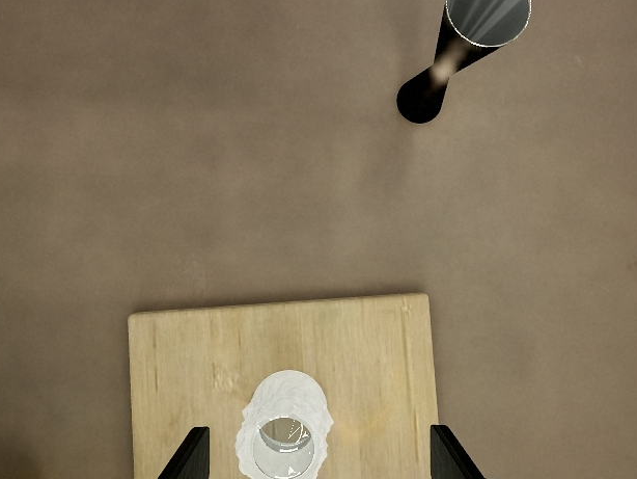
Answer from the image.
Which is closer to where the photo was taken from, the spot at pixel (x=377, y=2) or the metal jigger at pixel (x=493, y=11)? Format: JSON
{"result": "metal jigger at pixel (x=493, y=11)"}

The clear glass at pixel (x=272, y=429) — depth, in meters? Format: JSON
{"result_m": 0.213}

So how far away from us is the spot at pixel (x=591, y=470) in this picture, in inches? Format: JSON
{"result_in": 11.3}

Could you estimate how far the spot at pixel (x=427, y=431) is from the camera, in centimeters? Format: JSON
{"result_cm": 27.0}

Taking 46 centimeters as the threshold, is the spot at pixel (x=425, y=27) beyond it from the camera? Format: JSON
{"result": false}

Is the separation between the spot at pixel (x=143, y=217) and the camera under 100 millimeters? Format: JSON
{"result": false}

